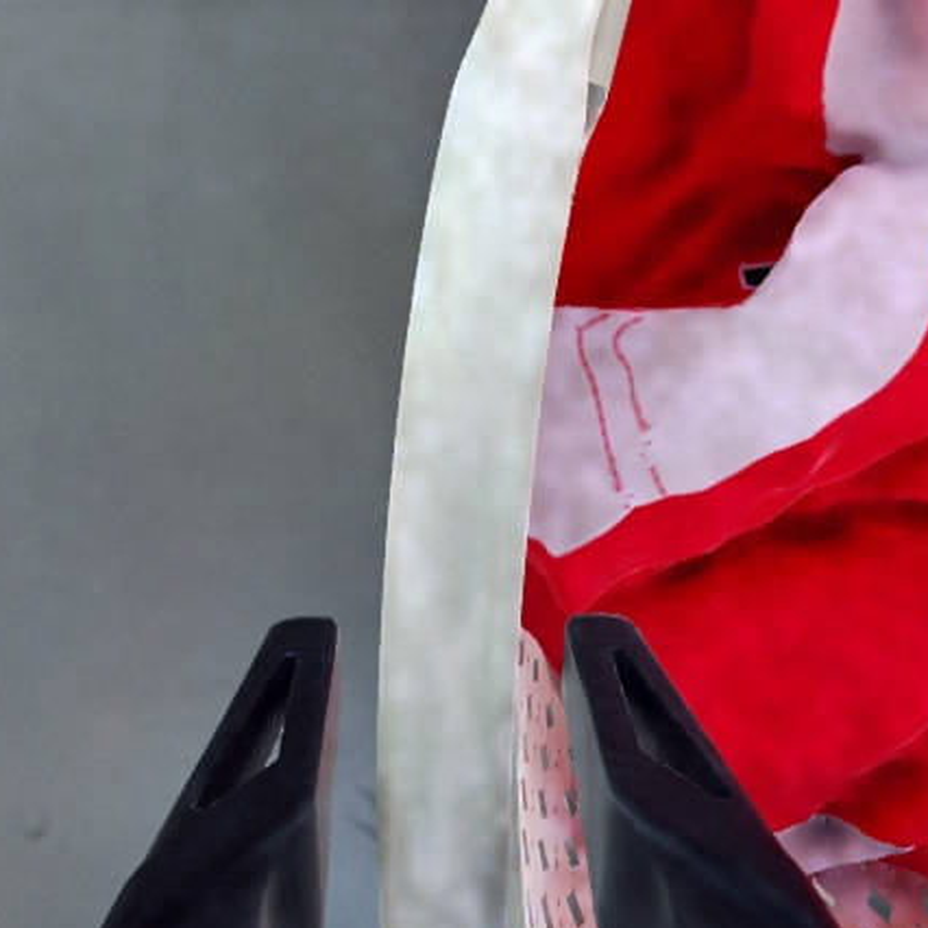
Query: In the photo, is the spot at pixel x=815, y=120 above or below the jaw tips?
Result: Above
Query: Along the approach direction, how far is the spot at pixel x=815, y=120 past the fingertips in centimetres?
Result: About 8.3 cm
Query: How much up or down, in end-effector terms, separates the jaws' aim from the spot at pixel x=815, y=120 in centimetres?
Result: Up: 2.5 cm
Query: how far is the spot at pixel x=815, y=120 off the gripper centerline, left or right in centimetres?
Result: Right: 5.2 cm
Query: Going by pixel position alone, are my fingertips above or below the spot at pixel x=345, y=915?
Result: Above
